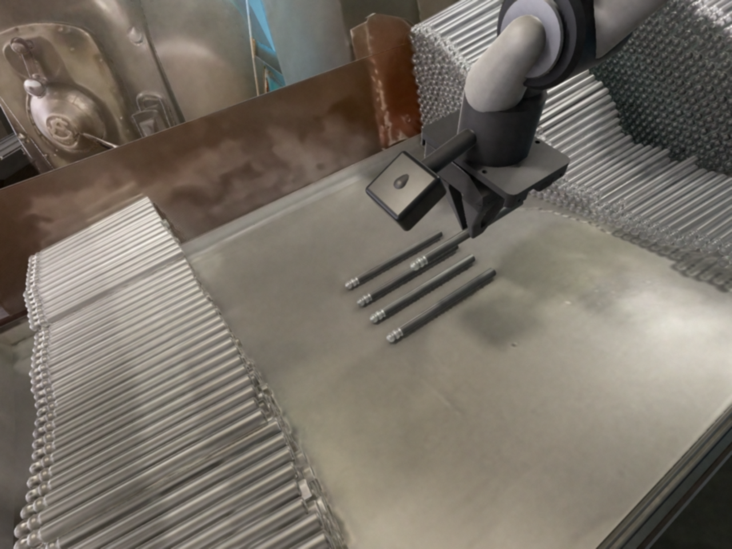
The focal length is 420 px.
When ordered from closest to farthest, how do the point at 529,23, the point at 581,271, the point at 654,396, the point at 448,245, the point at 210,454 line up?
the point at 529,23 < the point at 210,454 < the point at 654,396 < the point at 448,245 < the point at 581,271

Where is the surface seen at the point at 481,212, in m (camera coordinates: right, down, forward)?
(0.092, -0.049, 0.333)

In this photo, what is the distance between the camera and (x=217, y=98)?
93.7 cm

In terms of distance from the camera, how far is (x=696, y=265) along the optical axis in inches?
15.85

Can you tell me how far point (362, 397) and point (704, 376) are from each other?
0.26 meters

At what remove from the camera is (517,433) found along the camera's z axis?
308 millimetres

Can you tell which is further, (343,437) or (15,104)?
(15,104)

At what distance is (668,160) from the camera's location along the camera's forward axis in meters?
0.53

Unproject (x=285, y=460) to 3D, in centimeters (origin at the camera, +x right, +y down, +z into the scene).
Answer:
(-4.5, 10.4, 23.5)

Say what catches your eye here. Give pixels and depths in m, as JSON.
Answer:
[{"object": "metallic rod", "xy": [421, 259], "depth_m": 0.385}, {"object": "metal rod", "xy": [151, 239], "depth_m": 0.429}]

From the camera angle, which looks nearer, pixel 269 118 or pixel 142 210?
pixel 142 210

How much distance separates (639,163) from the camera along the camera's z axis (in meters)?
0.53

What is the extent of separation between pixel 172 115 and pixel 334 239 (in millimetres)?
638

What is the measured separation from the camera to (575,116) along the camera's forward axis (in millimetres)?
538

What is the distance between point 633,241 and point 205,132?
0.52 m

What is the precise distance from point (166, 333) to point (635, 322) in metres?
0.39

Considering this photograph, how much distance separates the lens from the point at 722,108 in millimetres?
490

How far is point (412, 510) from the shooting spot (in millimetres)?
282
